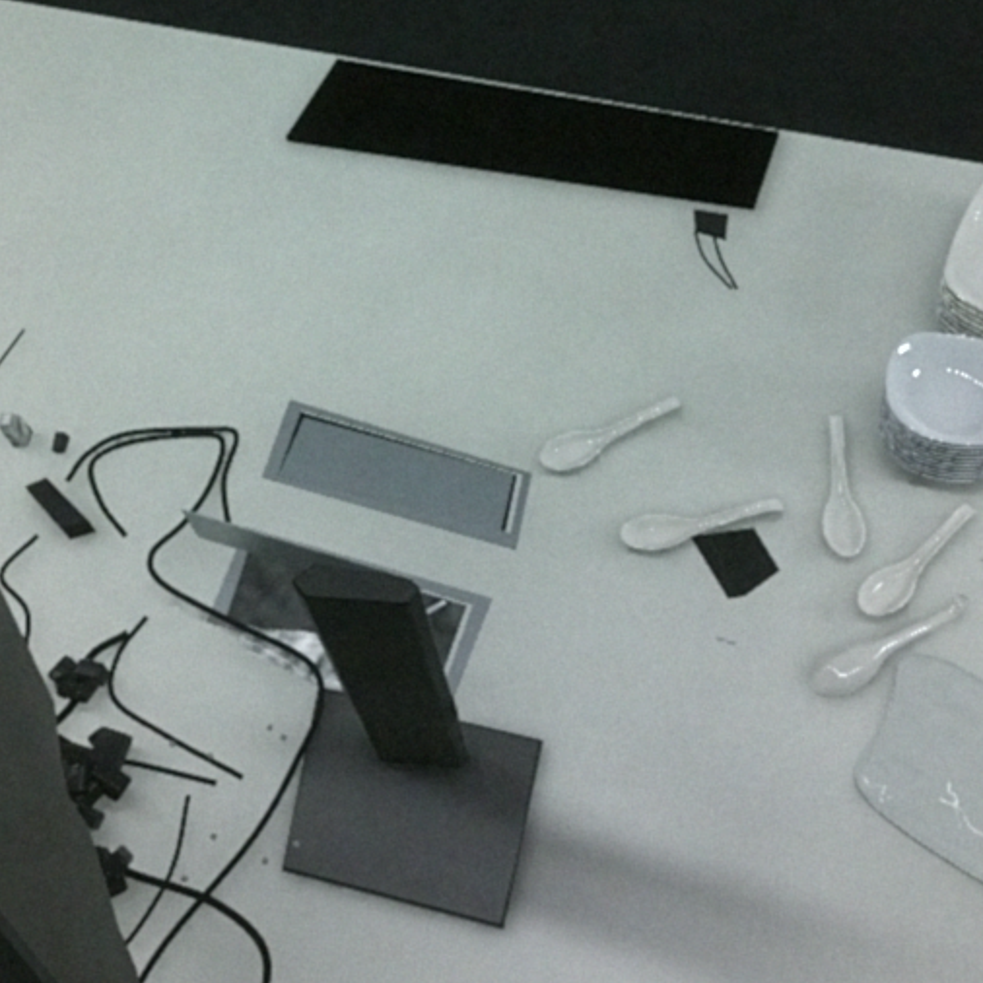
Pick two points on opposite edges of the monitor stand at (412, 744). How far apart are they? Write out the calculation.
Actual size ~ 20.7 cm
Edges: (318, 725), (537, 771)
Size in the image = sqrt((537 - 318)**2 + (771 - 725)**2) = 224 px
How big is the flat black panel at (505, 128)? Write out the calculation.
Actual size ~ 61.8 cm
Edges: (309, 99), (769, 168)
Size in the image = sqrt((769 - 309)**2 + (168 - 99)**2) = 465 px
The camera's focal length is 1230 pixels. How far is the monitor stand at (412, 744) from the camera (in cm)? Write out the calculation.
Depth = focal length * actual size / size in the image = 1230 * 20.7 / 224 = 113.7 cm
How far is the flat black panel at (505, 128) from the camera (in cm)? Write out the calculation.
Depth = focal length * actual size / size in the image = 1230 * 61.8 / 465 = 163.5 cm
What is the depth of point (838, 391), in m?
1.307
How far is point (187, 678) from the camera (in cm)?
119.3
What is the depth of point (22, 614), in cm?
125.7
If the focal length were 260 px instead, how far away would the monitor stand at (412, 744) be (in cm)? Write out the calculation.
Depth = focal length * actual size / size in the image = 260 * 20.7 / 224 = 24.0 cm
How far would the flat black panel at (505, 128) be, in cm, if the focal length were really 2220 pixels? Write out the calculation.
Depth = focal length * actual size / size in the image = 2220 * 61.8 / 465 = 295.0 cm
